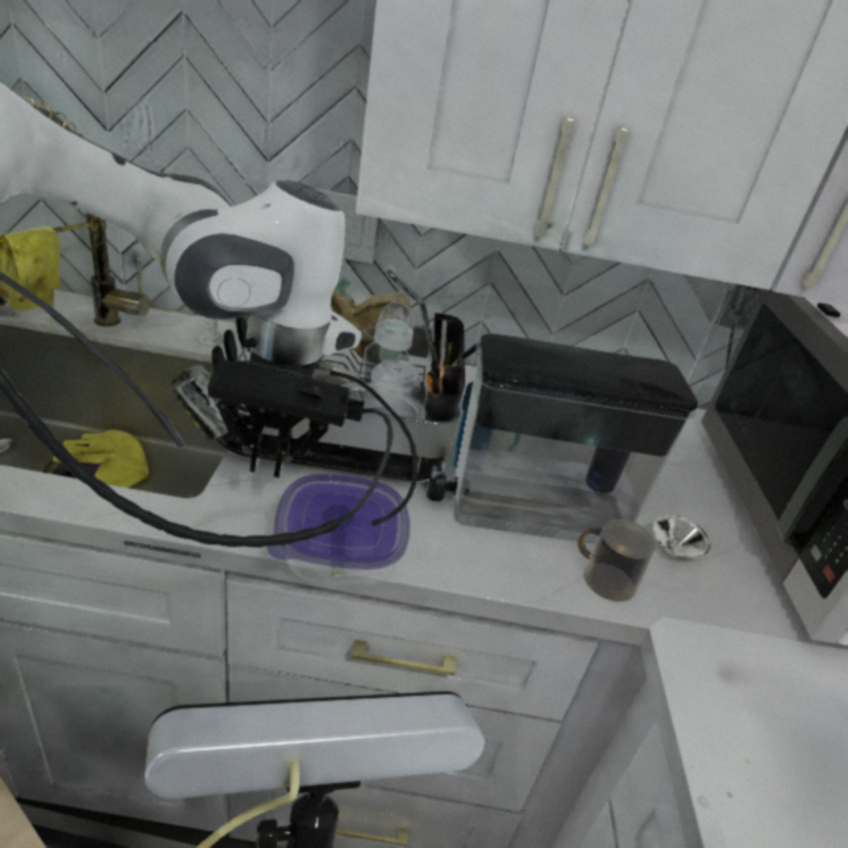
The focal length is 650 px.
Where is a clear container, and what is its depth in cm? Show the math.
Position in the image: (508, 476)
Endpoints: (463, 431), (652, 490)
Size in the image = sqrt((652 - 463)^2 + (490 - 431)^2) = 198 px
True size: about 27.7 cm
Depth = focal length * true size / size in the image = 650 * 27.7 / 198 = 90.9 cm
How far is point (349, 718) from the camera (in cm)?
34.4
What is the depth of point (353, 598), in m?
0.897
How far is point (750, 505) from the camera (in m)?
1.054
